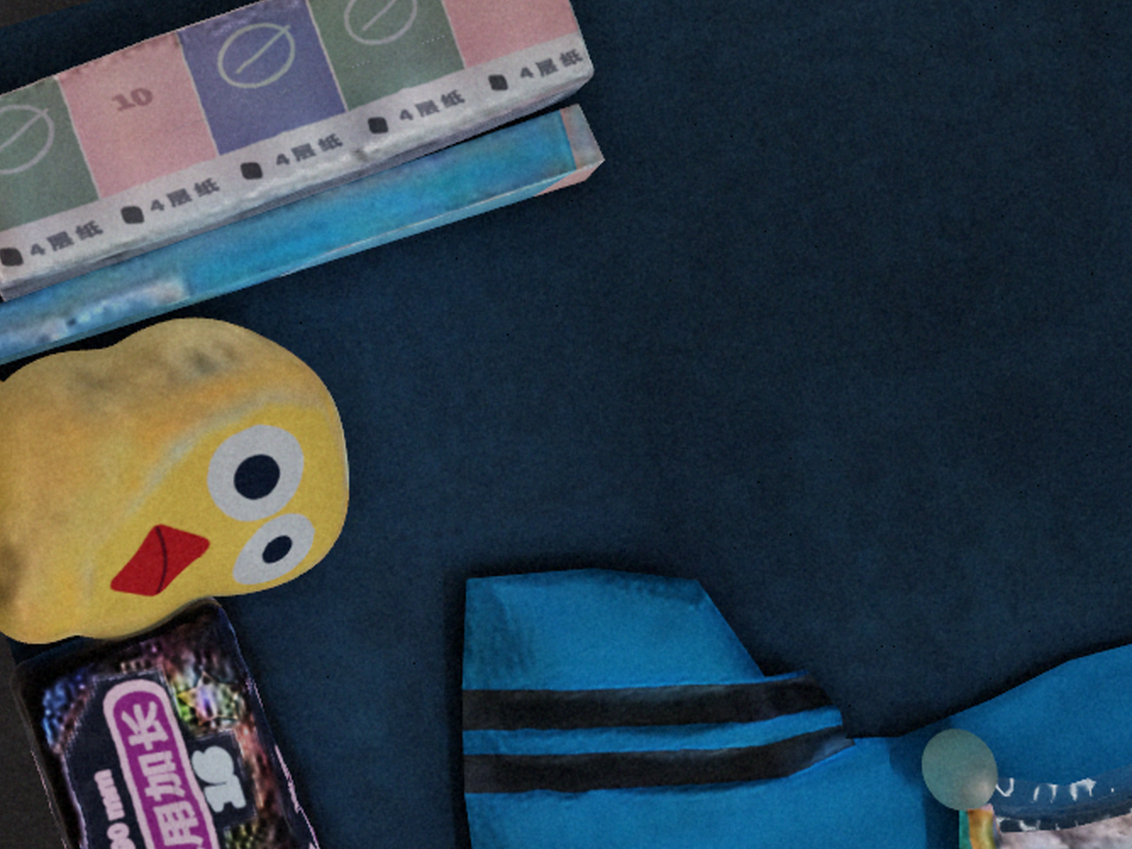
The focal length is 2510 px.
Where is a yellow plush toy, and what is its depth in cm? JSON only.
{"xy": [134, 505], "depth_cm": 97.2}
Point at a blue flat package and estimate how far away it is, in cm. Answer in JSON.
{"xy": [316, 222], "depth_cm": 104.2}
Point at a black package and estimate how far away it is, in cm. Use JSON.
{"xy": [204, 824], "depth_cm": 101.5}
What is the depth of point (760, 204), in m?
1.090
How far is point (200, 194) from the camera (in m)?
1.033
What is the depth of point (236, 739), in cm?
101.9
